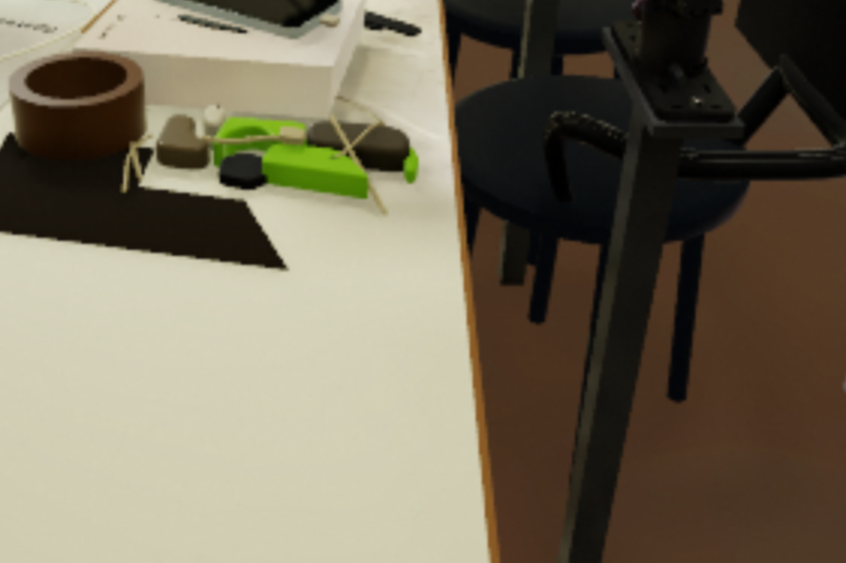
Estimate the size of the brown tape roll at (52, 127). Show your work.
True size ~ 9.5 cm
Opposite edges: (12, 105), (144, 105)
Size in the image = 144 - 12 = 132 px
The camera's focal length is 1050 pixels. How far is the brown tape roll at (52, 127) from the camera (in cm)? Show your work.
Distance from the camera = focal length * true size / size in the image = 1050 * 9.5 / 132 = 75.6 cm
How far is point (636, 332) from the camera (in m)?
1.12
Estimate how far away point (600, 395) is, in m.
1.16
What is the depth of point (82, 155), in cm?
79.4
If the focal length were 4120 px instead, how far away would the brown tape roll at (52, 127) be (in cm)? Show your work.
Distance from the camera = focal length * true size / size in the image = 4120 * 9.5 / 132 = 296.5 cm
